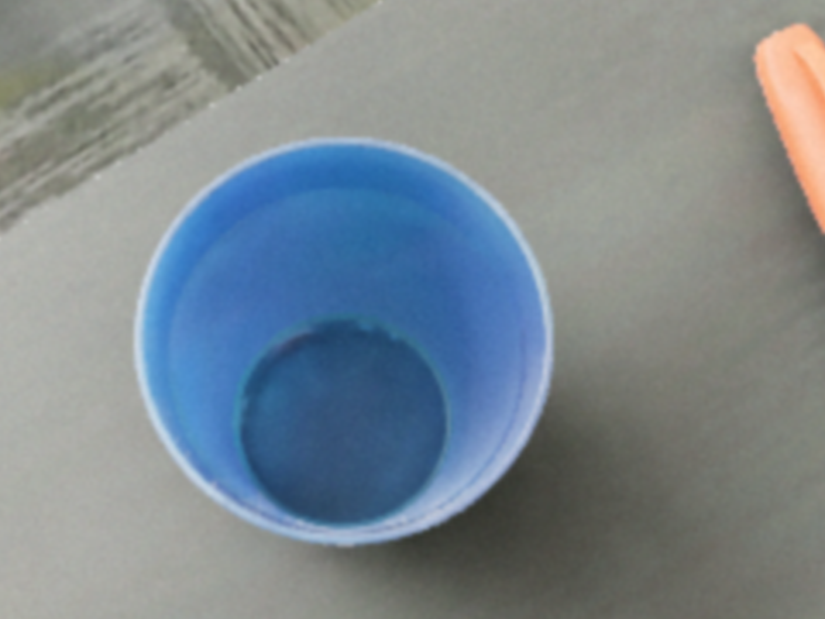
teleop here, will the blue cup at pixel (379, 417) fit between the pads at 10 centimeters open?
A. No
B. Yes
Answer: B. Yes
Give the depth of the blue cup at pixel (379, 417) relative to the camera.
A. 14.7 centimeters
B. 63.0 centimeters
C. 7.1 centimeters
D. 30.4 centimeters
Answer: D. 30.4 centimeters
